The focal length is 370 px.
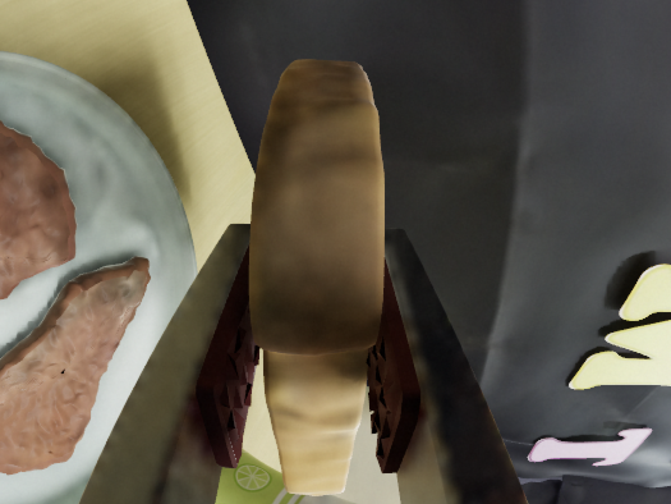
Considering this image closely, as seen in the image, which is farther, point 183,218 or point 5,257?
point 183,218

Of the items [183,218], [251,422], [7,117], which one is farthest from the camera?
[251,422]

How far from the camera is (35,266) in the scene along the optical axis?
0.115 meters

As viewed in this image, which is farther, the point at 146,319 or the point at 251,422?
the point at 251,422

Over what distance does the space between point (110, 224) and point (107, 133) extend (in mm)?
46

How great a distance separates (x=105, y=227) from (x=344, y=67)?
147 mm

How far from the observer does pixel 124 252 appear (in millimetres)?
170

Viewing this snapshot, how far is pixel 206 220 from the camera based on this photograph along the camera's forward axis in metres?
0.230

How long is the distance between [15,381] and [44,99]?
116 mm

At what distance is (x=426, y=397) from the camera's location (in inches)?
1.36

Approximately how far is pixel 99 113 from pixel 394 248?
0.136 meters

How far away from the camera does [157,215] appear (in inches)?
6.81

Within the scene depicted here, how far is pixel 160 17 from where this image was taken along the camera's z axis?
0.162m

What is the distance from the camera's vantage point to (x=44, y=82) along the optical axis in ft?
0.325

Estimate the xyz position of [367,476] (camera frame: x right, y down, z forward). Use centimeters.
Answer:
(3.7, 25.9, 37.7)

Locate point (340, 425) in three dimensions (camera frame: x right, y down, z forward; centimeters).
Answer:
(0.1, 3.1, 6.2)

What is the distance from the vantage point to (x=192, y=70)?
19.3 centimetres
